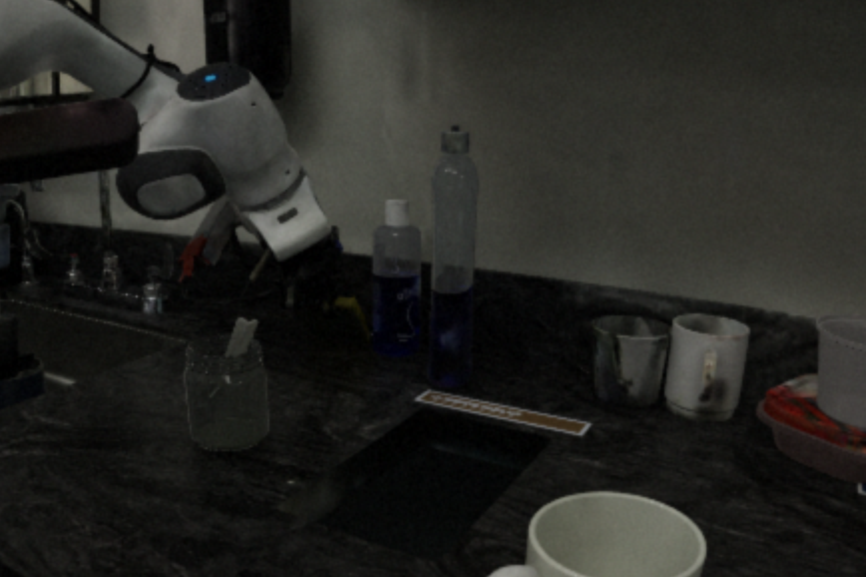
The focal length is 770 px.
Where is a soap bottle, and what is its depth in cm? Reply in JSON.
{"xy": [388, 290], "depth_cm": 88.2}
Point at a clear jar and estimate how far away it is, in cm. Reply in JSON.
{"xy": [232, 388], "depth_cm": 64.3}
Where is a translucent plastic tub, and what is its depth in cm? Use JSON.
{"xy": [857, 380], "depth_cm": 54.1}
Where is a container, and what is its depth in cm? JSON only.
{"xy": [799, 430], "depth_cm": 57.7}
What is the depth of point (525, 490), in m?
0.59
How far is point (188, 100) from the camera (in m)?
0.68
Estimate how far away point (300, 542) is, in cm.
52.4
